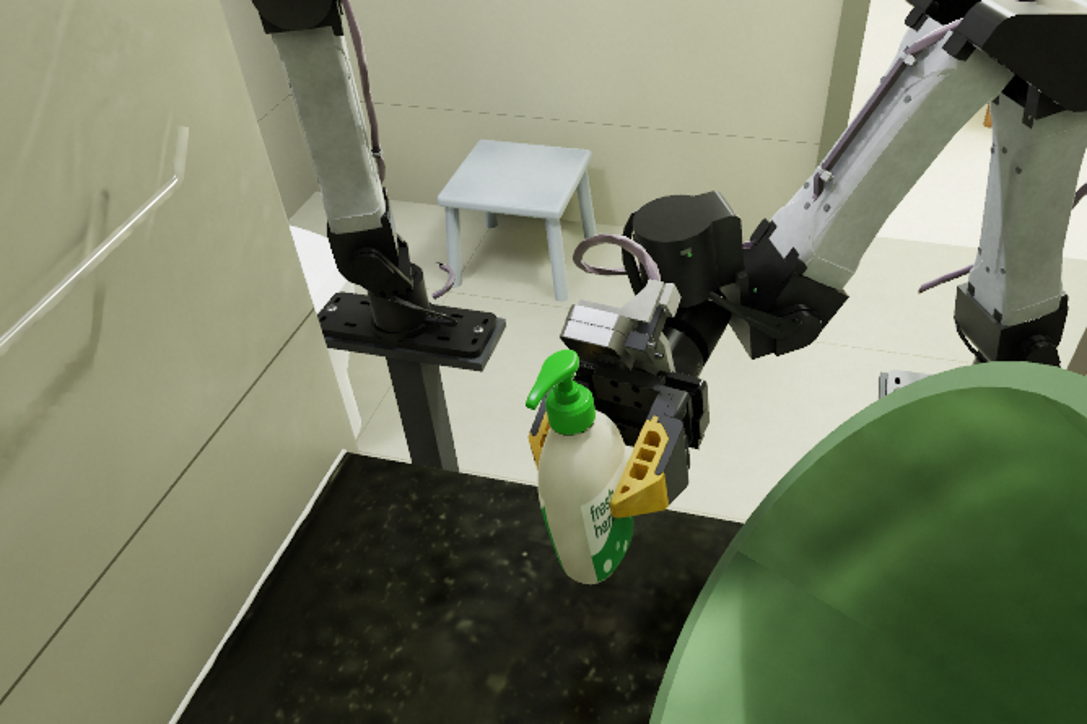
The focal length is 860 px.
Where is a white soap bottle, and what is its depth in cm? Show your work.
Pixel: (580, 501)
Endpoints: (540, 501), (613, 495)
Size in the image = √((613 - 540)² + (501 - 495)²) = 73 px
Actual size ≈ 4.6 cm
Depth = focal length · actual size / size in the image = 860 · 4.6 / 73 = 54.2 cm
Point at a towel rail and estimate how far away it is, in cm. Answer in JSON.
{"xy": [101, 249], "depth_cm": 45.3}
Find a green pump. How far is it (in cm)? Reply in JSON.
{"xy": [570, 407], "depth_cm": 50.4}
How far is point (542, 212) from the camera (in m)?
2.086
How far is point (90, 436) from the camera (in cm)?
53.2
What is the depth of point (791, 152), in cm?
223.0
